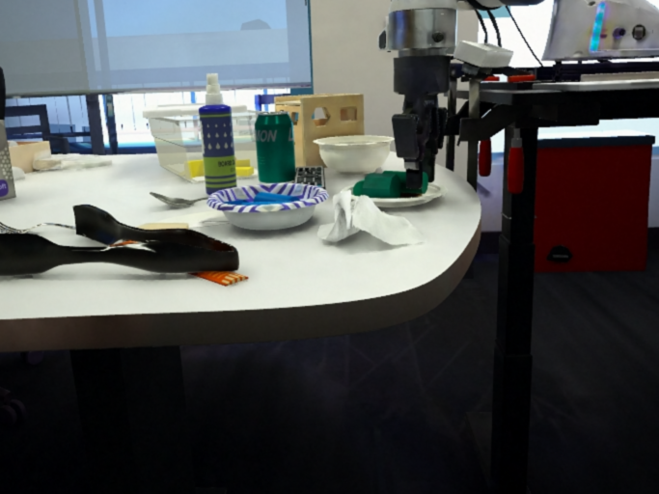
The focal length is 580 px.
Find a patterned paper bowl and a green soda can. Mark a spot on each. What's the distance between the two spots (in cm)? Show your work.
Patterned paper bowl: pixel (283, 218), depth ≈ 68.4 cm
Green soda can: pixel (272, 138), depth ≈ 96.3 cm
Offset across the image ≈ 13.8 cm
Depth offset = 96.3 - 68.4 = 27.9 cm
Distance = √(offset across the image² + depth offset²) = √(13.8² + 27.9²) = 31.1 cm
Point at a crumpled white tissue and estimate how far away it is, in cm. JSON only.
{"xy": [372, 222], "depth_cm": 61.6}
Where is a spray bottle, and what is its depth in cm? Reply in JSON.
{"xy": [219, 160], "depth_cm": 91.3}
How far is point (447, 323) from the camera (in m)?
2.223
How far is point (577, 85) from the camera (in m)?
0.707
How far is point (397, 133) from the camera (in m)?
0.743
